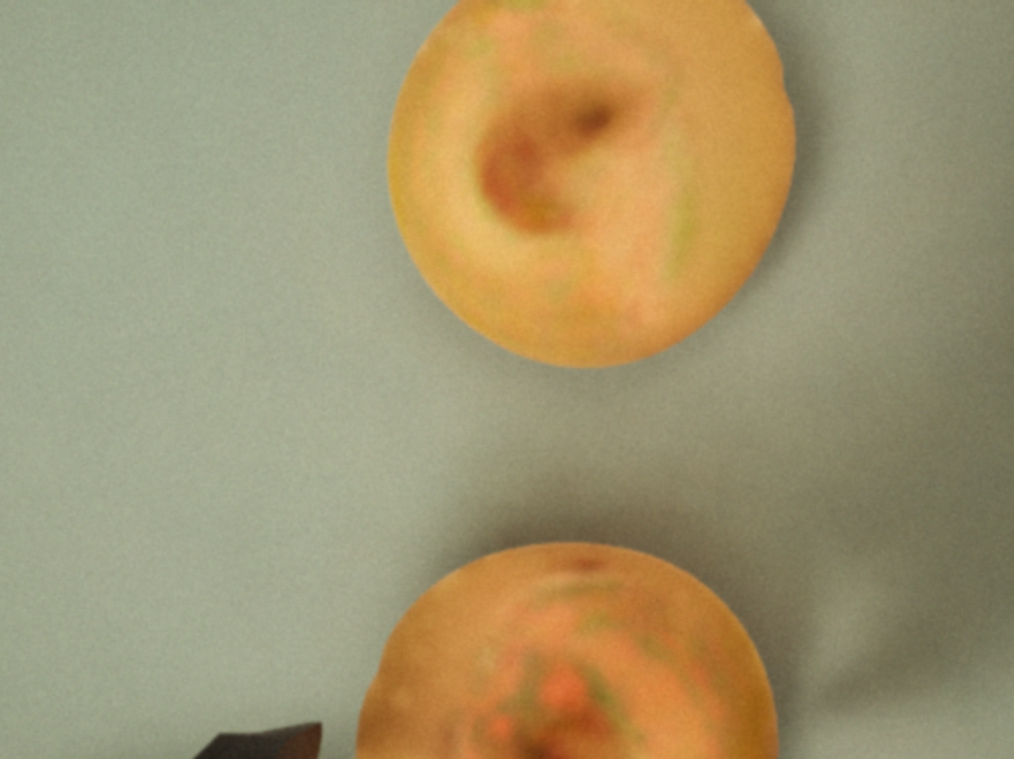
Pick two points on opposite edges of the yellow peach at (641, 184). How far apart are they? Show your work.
Physical size ≈ 8.6 cm
Edge pixels: (388, 184), (791, 184)
Size in the image = 791 − 388 = 403 px
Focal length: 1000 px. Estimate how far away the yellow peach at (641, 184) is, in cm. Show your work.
Depth = focal length × physical size ÷ size in the image = 1000 × 8.6 ÷ 403 = 21.3 cm
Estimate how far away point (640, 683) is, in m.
0.19
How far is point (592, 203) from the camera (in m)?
0.20
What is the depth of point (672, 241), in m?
0.20
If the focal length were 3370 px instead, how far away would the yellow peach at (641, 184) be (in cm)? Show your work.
Depth = focal length × physical size ÷ size in the image = 3370 × 8.6 ÷ 403 = 71.9 cm
